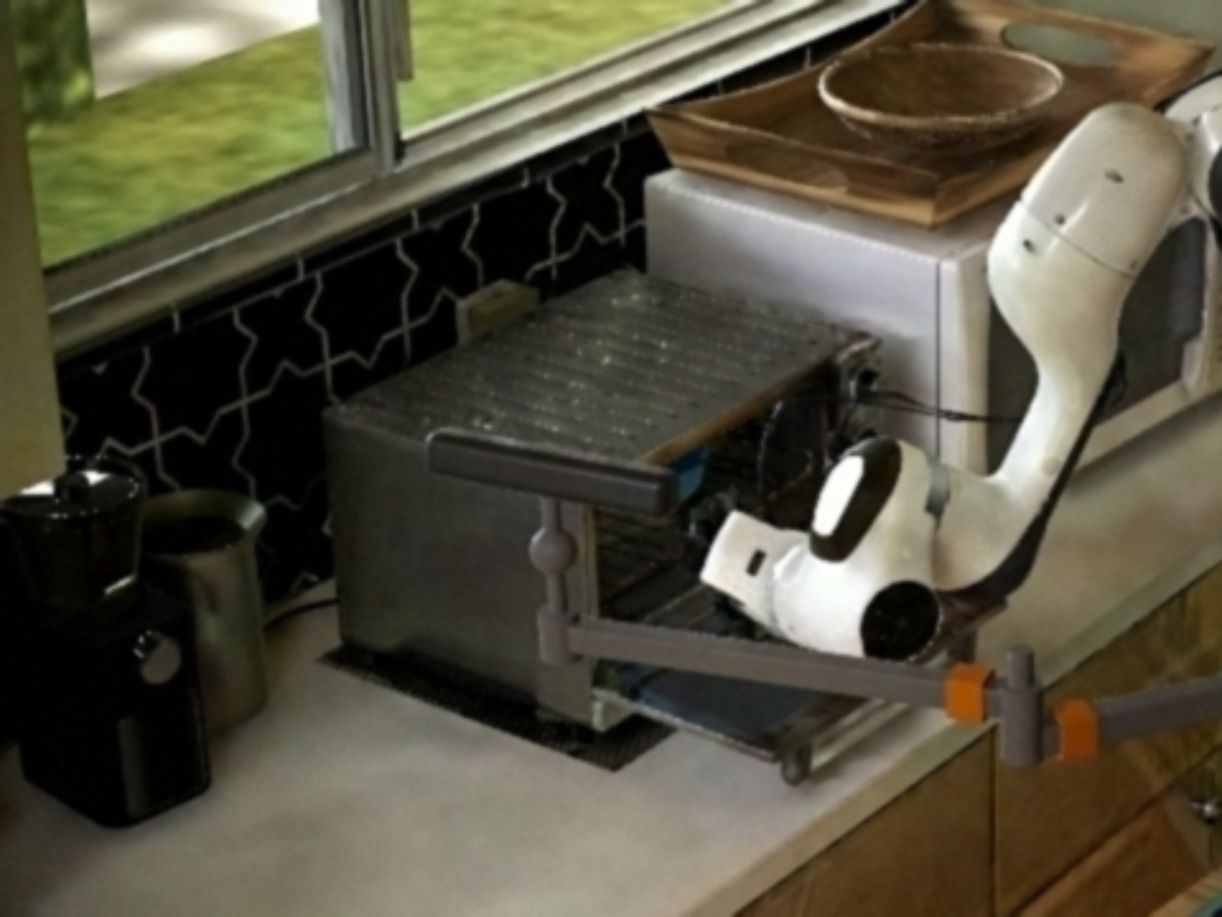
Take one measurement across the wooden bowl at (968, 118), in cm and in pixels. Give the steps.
Real span: about 23.9 cm
Edges: (822, 99), (1063, 99)
Span in pixels = 1063 - 822 = 241 px
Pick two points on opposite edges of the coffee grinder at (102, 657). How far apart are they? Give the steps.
Real span: about 31.1 cm
Edges: (75, 456), (125, 827)
Span in pixels = sqrt((125 - 75)^2 + (827 - 456)^2) = 374 px
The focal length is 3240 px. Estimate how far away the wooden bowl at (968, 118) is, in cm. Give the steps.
Distance = focal length * real span / span in pixels = 3240 * 23.9 / 241 = 321.3 cm
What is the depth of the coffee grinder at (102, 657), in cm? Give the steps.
Distance = focal length * real span / span in pixels = 3240 * 31.1 / 374 = 269.4 cm
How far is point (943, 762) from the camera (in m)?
2.843
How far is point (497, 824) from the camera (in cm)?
268.5
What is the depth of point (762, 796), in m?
2.719
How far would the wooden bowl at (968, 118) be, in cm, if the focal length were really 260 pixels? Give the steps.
Distance = focal length * real span / span in pixels = 260 * 23.9 / 241 = 25.8 cm
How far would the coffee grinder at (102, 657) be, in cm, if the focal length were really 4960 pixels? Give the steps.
Distance = focal length * real span / span in pixels = 4960 * 31.1 / 374 = 412.4 cm
